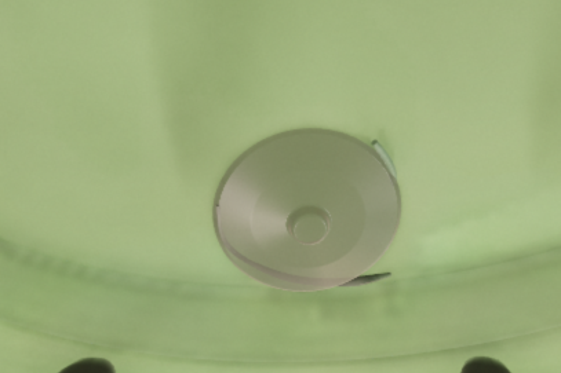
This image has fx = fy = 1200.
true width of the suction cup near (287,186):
3cm
